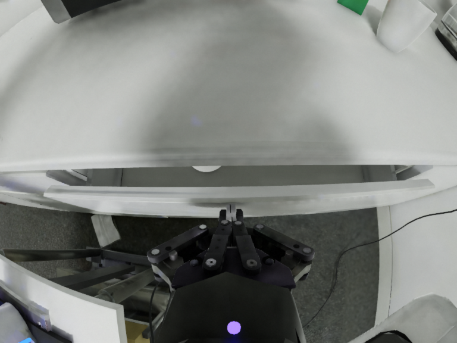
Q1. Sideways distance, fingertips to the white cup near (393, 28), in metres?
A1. Right by 0.23 m

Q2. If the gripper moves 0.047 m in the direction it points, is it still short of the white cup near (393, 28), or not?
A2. No

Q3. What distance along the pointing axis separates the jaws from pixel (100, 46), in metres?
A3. 0.04 m

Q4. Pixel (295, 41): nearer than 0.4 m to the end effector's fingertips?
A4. Yes

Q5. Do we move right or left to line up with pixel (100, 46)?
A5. Left

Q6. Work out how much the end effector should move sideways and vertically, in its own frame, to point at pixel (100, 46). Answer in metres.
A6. Left by 0.17 m; up by 0.21 m

